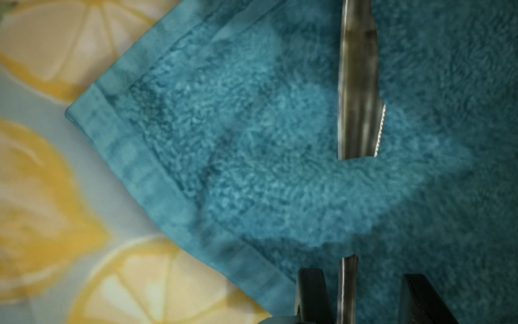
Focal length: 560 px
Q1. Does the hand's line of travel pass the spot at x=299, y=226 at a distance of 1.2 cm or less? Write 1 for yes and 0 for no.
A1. 0

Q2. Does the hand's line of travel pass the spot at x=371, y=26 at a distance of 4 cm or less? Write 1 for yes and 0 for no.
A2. 0

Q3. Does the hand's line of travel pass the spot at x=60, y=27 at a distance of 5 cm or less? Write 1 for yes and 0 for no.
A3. 0

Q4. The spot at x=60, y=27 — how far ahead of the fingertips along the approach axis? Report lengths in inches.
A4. 0.9 in

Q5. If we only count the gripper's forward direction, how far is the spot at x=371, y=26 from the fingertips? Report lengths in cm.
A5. 1.2 cm

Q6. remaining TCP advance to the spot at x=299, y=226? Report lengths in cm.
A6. 1.5 cm

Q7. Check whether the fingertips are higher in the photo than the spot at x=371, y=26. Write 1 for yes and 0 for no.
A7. 0

